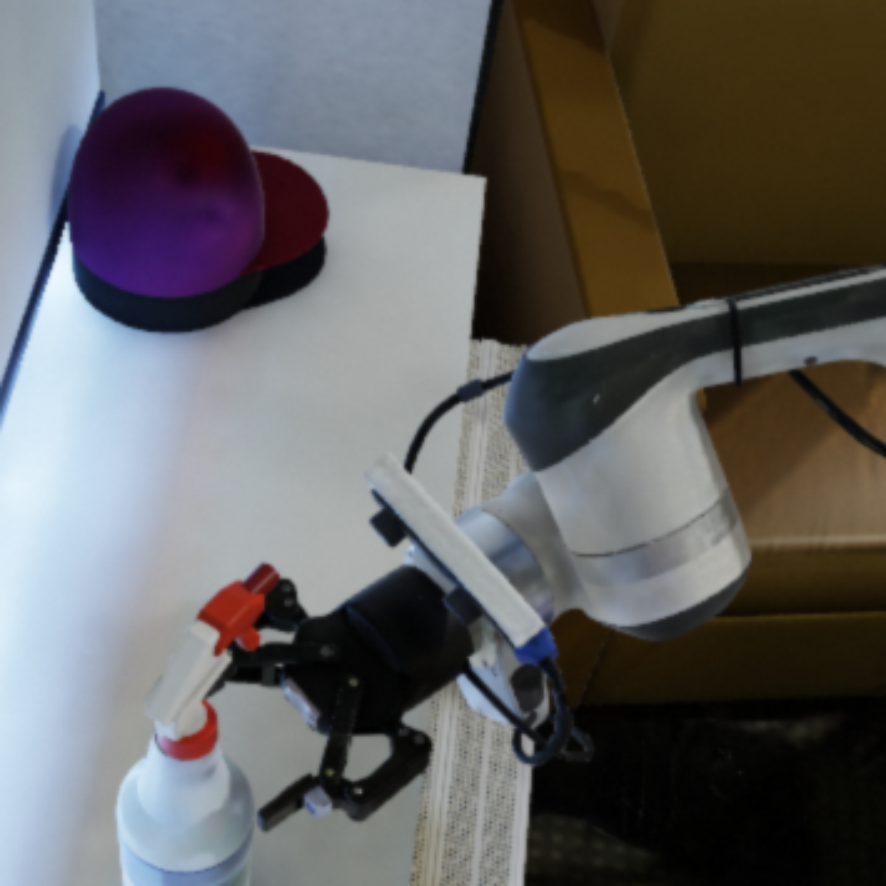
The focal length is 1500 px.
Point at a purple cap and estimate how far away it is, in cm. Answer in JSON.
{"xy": [183, 225], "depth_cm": 123.3}
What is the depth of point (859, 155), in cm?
187.2
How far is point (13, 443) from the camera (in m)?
1.24
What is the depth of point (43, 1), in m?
1.16
